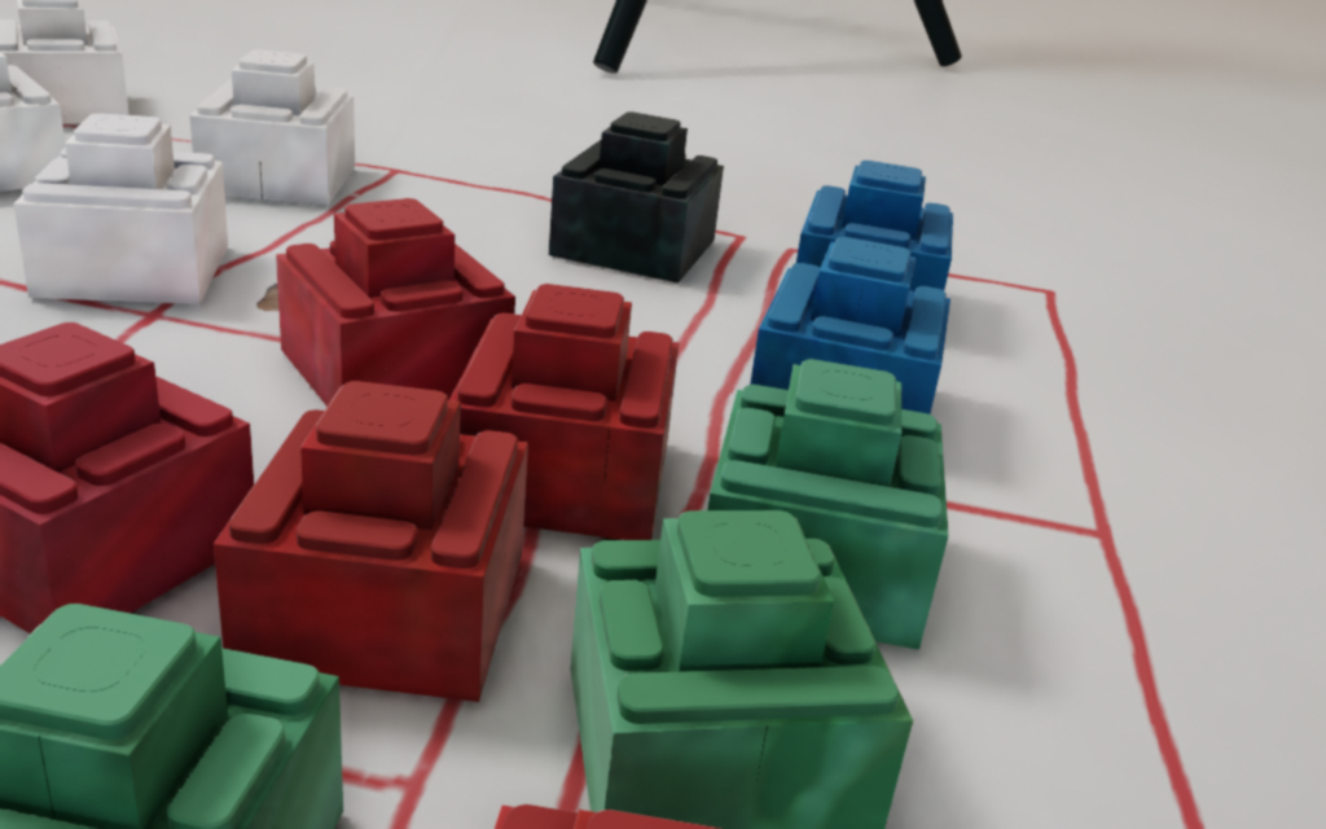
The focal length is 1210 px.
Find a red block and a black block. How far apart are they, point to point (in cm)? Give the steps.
Red block: pixel (377, 543), depth ≈ 14.2 cm
Black block: pixel (639, 180), depth ≈ 27.1 cm
Difference across the image ≈ 7.3 cm
Depth difference = 27.1 − 14.2 = 12.9 cm
Straight-line distance = √(difference across the image² + depth difference²) = √(7.3² + 12.9²) = 14.8 cm
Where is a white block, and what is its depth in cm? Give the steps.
Location: (131, 220)
Edges: (12, 203), (225, 211)
Span in pixels = √((225 − 12)² + (211 − 203)²) = 213 px
Physical span ≈ 4.2 cm
Distance = focal length × physical span / span in pixels = 1210 × 4.2 / 213 = 23.9 cm
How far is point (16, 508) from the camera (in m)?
0.144
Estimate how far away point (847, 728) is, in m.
0.126
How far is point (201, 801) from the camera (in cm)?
10.6
